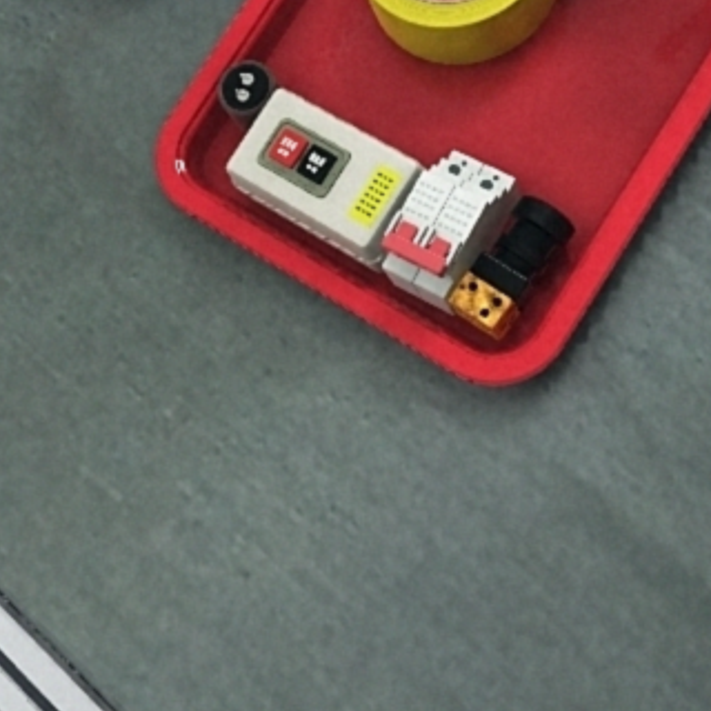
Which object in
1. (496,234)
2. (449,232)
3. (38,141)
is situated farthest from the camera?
(38,141)

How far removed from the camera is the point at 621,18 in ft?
2.501

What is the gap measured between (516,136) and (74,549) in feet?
1.093

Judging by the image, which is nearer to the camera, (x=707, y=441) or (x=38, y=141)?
(x=707, y=441)

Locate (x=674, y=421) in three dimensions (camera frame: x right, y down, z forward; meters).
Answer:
(0.161, 0.033, 0.716)

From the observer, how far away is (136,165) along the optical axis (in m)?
0.810

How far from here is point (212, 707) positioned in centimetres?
73.6

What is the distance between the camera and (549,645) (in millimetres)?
707

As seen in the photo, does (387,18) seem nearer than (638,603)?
No

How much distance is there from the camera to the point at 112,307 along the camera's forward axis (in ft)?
2.609

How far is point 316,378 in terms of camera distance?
76.0 centimetres

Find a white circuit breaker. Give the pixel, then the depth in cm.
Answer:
[476, 216], 69.6 cm

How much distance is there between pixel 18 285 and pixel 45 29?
0.164 m

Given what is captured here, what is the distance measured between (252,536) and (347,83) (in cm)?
26.1

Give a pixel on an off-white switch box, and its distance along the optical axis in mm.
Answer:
[358,201], 719 mm

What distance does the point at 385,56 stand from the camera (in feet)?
2.585

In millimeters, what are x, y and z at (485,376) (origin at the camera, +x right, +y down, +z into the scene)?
(66, 10, 715)

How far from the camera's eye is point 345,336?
76.2 cm

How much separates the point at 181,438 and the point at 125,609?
0.315ft
